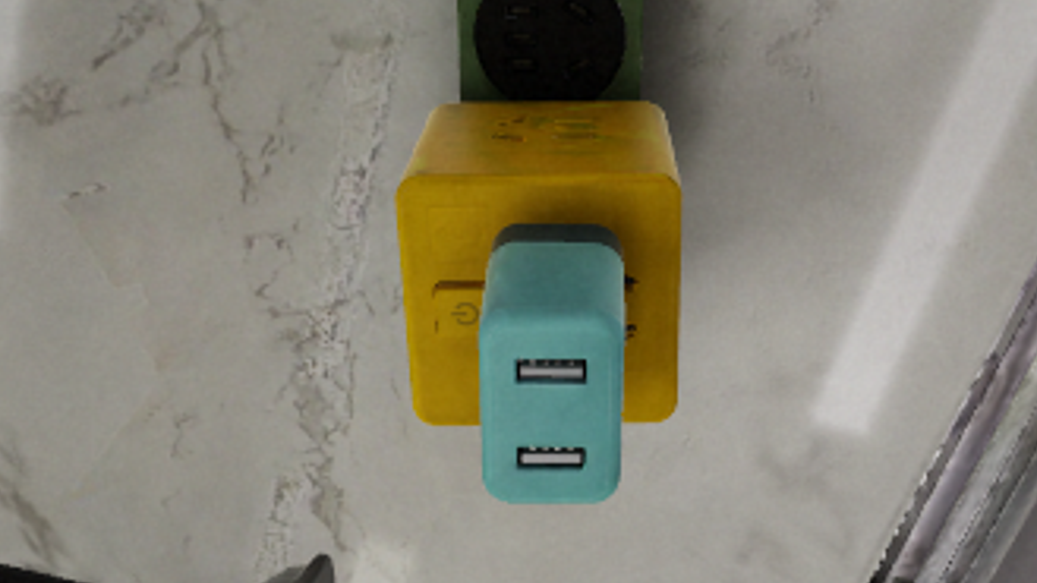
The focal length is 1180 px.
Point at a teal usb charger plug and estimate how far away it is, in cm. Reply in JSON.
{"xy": [531, 332], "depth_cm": 20.4}
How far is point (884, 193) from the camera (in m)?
0.342
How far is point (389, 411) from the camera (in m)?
0.366
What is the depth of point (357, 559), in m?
0.389
